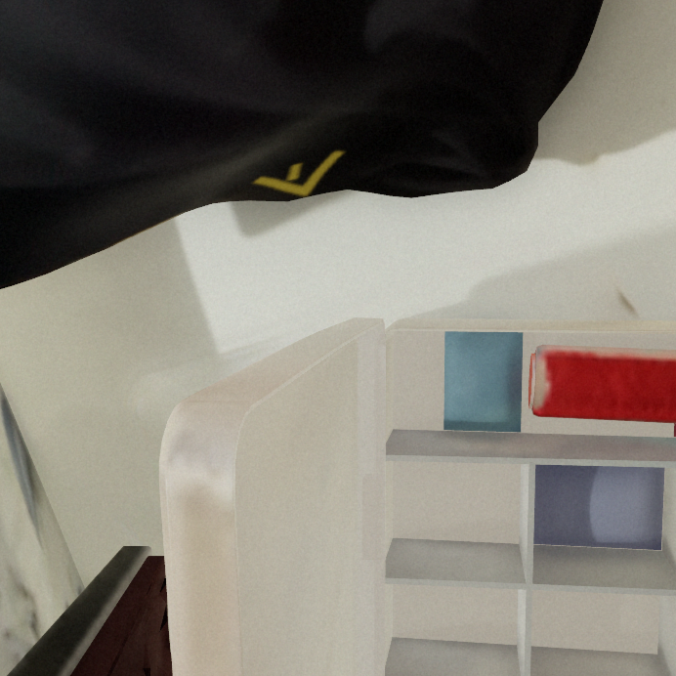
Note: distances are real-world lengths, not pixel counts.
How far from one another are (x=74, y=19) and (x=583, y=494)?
6.68 inches

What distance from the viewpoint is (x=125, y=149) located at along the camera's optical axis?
0.162m

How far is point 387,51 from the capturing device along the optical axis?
16.8 centimetres

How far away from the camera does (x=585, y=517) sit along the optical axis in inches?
8.76

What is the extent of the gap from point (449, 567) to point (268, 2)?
0.489ft

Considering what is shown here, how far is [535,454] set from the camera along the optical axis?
20.8 cm

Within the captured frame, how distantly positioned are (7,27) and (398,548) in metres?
0.164

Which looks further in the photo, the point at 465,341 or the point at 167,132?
the point at 465,341

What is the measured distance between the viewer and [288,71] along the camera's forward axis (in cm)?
15.9

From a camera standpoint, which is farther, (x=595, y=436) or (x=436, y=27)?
(x=595, y=436)

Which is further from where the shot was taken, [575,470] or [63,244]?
[575,470]

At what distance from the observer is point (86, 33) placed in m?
0.150

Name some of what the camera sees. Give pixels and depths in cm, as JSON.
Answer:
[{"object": "red thread spool", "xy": [604, 375], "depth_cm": 21.6}]

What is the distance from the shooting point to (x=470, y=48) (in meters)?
0.180

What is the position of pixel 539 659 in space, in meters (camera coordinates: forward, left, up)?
(0.232, -0.058, -0.092)

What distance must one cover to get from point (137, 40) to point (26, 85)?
0.93 inches

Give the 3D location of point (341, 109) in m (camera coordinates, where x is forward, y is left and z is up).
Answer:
(0.180, -0.001, 0.050)

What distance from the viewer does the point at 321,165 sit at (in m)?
0.200
